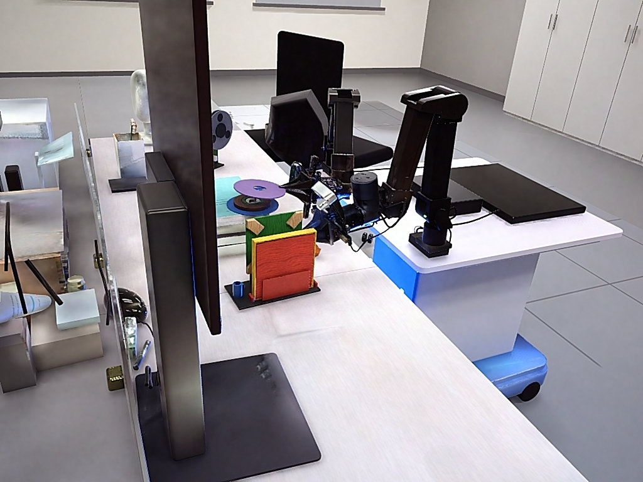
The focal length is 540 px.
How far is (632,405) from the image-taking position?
201.3 centimetres

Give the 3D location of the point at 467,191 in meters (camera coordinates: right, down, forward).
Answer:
(0.454, -0.155, 1.673)

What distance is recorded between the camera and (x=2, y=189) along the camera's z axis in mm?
1349

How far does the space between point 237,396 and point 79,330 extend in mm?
304

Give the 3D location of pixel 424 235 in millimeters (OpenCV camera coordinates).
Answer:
(259, -15, 1358)

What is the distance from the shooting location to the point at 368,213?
48.11 inches

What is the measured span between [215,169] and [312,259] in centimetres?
80.7

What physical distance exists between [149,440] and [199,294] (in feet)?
1.005

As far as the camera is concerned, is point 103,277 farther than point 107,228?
No

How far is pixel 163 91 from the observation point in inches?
25.86

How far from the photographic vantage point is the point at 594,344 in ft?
7.652

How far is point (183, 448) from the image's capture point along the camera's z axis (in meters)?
0.755

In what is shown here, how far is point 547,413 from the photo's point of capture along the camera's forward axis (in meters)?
1.948

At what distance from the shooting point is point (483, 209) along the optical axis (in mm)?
1670

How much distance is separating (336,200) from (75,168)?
1.031 m

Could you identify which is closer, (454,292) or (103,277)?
(103,277)
